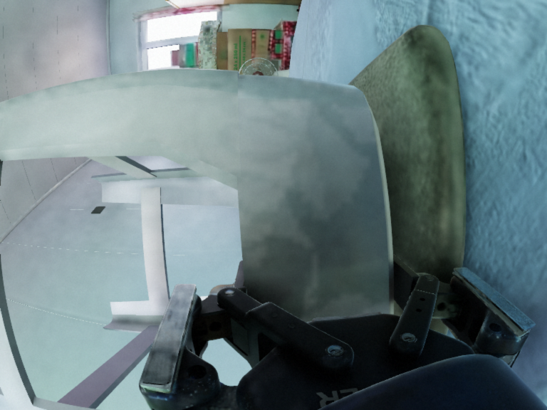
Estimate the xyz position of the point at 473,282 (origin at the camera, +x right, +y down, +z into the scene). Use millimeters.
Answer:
(97, 37, 92)

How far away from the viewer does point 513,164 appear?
0.280 feet

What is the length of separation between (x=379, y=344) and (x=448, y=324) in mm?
66

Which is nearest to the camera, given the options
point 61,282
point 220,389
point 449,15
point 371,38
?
point 220,389

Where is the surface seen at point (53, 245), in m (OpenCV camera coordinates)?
(-1.497, 0.278, 1.250)

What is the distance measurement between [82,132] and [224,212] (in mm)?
1592

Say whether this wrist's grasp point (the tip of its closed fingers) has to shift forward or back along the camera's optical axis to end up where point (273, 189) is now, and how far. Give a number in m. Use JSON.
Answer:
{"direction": "back", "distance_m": 0.045}

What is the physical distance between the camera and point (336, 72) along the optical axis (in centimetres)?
35.2

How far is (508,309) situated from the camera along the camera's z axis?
65mm

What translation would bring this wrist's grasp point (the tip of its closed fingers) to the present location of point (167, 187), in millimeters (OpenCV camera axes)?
(-226, -72, 276)

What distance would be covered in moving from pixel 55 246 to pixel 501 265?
6.479ft

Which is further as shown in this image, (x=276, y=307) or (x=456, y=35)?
(x=456, y=35)

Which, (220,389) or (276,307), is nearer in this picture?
(220,389)

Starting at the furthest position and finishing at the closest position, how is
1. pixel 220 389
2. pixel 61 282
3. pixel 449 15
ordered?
pixel 61 282 → pixel 449 15 → pixel 220 389

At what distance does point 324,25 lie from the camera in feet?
1.259

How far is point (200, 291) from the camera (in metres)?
1.099

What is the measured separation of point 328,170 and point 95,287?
1384mm

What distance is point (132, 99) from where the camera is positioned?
117mm

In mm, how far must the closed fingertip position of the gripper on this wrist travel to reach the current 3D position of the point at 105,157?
298

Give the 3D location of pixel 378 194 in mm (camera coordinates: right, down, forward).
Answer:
(57, -6, 130)

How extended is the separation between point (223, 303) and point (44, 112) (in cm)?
16.2

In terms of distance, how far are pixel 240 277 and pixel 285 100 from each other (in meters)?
0.097

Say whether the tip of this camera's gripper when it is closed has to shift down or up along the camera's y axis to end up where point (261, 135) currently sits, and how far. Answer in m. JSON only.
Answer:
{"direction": "up", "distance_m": 0.075}

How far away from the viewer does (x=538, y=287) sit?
66 mm

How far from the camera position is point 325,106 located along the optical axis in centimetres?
13.1

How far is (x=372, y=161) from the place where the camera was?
132 mm
